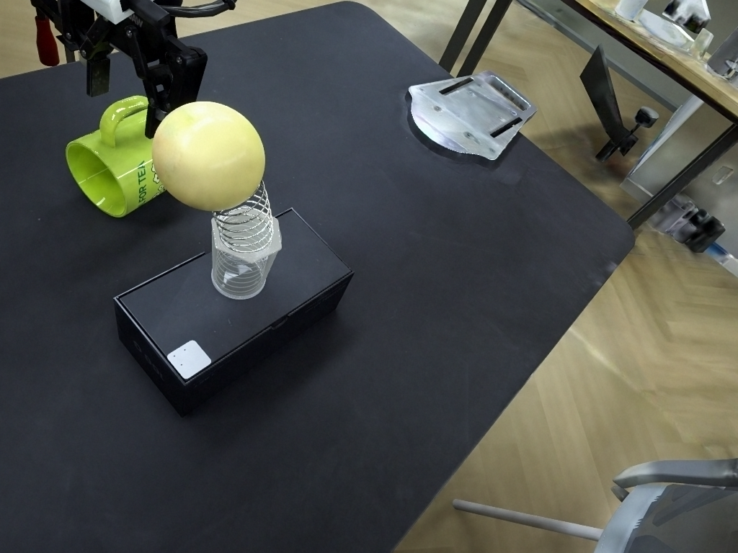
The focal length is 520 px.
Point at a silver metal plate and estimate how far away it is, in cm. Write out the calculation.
Pixel: (447, 124)
Opposite edges: (429, 82), (506, 147)
Size in the image = √((506 − 429)² + (147 − 82)²) = 101 px
True size ≈ 17.4 cm
Depth = focal length × true size ÷ size in the image = 520 × 17.4 ÷ 101 = 89.6 cm
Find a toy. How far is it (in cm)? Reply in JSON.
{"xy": [208, 148], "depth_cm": 31.9}
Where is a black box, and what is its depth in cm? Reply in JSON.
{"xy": [171, 325], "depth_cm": 43.3}
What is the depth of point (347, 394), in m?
0.532
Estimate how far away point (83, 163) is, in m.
0.550
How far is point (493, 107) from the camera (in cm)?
90.0
